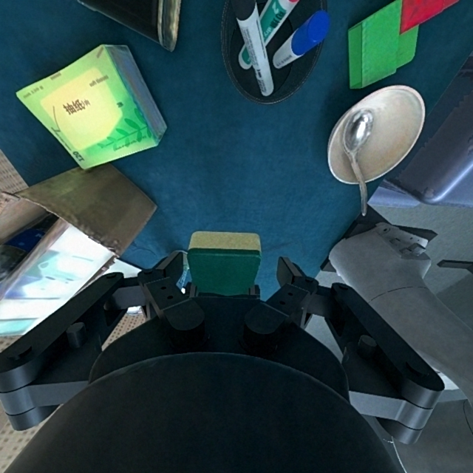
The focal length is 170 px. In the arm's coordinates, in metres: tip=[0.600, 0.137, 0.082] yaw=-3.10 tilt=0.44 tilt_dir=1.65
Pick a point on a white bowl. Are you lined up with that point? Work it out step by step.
White bowl: at (402, 106)
Going straight down, the gripper lands at: (230, 258)
Gap right in the picture: about 0.217 m
Gap up in the picture: about 0.116 m
Picture right, in the arm's axes = (cos(yaw), sin(yaw)) = (cos(-3.10), sin(-3.10)) = (-0.999, -0.042)
Picture up, in the arm's axes = (-sin(yaw), cos(yaw)) = (0.042, -0.999)
Move = gap right * picture right + gap up * picture up = 0.217 * (-0.999, -0.042) + 0.116 * (0.042, -0.999) = (-0.212, -0.125) m
Target = tip + move = (0.600, 0.137) + (-0.212, -0.125) = (0.388, 0.012) m
Length of the move = sqrt((-0.212)^2 + (-0.125)^2) = 0.246 m
Lined up (within 0.02 m)? 0.246 >= 0.02, so no
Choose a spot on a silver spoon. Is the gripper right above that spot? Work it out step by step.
Silver spoon: at (358, 121)
Going straight down, the gripper lands at: (230, 258)
Gap right in the picture: about 0.187 m
Gap up in the picture: about 0.094 m
Picture right, in the arm's axes = (cos(yaw), sin(yaw)) = (cos(-3.10), sin(-3.10)) = (-0.999, -0.042)
Picture up, in the arm's axes = (-sin(yaw), cos(yaw)) = (0.042, -0.999)
Move = gap right * picture right + gap up * picture up = 0.187 * (-0.999, -0.042) + 0.094 * (0.042, -0.999) = (-0.183, -0.102) m
Target = tip + move = (0.600, 0.137) + (-0.183, -0.102) = (0.417, 0.035) m
Length of the move = sqrt((-0.183)^2 + (-0.102)^2) = 0.210 m
Lined up (within 0.02 m)? 0.210 >= 0.02, so no
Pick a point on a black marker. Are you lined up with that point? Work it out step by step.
Black marker: at (254, 40)
Going straight down, the gripper lands at: (230, 258)
Gap right in the picture: about 0.014 m
Gap up in the picture: about 0.157 m
Picture right, in the arm's axes = (cos(yaw), sin(yaw)) = (cos(-3.10), sin(-3.10)) = (-0.999, -0.042)
Picture up, in the arm's axes = (-sin(yaw), cos(yaw)) = (0.042, -0.999)
Move = gap right * picture right + gap up * picture up = 0.014 * (-0.999, -0.042) + 0.157 * (0.042, -0.999) = (-0.007, -0.157) m
Target = tip + move = (0.600, 0.137) + (-0.007, -0.157) = (0.593, -0.020) m
Length of the move = sqrt((-0.007)^2 + (-0.157)^2) = 0.157 m
Lined up (within 0.02 m)? 0.157 >= 0.02, so no
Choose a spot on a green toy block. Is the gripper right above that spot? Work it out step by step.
Green toy block: at (365, 43)
Going straight down, the gripper lands at: (230, 258)
Gap right in the picture: about 0.142 m
Gap up in the picture: about 0.167 m
Picture right, in the arm's axes = (cos(yaw), sin(yaw)) = (cos(-3.10), sin(-3.10)) = (-0.999, -0.042)
Picture up, in the arm's axes = (-sin(yaw), cos(yaw)) = (0.042, -0.999)
Move = gap right * picture right + gap up * picture up = 0.142 * (-0.999, -0.042) + 0.167 * (0.042, -0.999) = (-0.135, -0.173) m
Target = tip + move = (0.600, 0.137) + (-0.135, -0.173) = (0.465, -0.036) m
Length of the move = sqrt((-0.135)^2 + (-0.173)^2) = 0.219 m
Lined up (within 0.02 m)? 0.219 >= 0.02, so no
